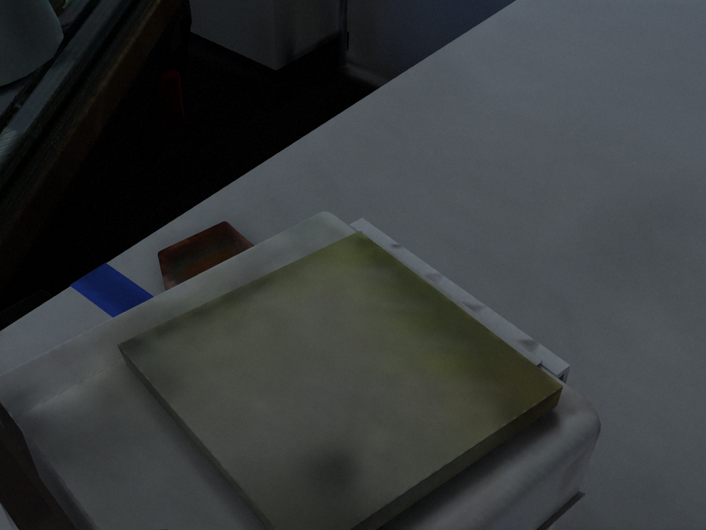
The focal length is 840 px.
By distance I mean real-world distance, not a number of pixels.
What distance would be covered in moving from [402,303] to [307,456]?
0.06m

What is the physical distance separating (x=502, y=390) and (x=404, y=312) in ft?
0.11

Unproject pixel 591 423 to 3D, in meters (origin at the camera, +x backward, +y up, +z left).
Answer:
(-0.217, -0.041, -0.062)

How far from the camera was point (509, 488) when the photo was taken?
201 millimetres

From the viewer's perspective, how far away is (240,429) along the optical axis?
0.639ft

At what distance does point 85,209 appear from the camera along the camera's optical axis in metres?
0.68

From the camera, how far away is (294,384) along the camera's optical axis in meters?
0.20

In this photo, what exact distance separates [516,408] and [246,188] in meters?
0.33

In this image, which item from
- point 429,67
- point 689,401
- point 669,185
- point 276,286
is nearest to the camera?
point 276,286

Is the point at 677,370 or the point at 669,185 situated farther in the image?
the point at 669,185

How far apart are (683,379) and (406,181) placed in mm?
200

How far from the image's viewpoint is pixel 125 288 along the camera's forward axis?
17.40 inches

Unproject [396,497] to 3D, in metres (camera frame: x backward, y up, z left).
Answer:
(-0.182, -0.051, -0.009)

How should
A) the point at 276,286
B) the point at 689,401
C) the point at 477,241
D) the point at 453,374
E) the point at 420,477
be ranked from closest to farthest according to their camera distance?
the point at 420,477, the point at 453,374, the point at 276,286, the point at 689,401, the point at 477,241

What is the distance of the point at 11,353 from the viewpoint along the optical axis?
0.41 m

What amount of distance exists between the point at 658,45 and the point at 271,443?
1.868ft

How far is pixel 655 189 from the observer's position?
51.6 cm

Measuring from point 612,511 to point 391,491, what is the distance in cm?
20.2

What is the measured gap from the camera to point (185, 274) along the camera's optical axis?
16.85 inches

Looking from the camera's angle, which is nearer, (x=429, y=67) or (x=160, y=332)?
(x=160, y=332)

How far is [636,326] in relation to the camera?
1.410 ft

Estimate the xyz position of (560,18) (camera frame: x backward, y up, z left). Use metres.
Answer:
(-0.684, 0.201, -0.169)

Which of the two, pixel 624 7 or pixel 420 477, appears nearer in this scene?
pixel 420 477
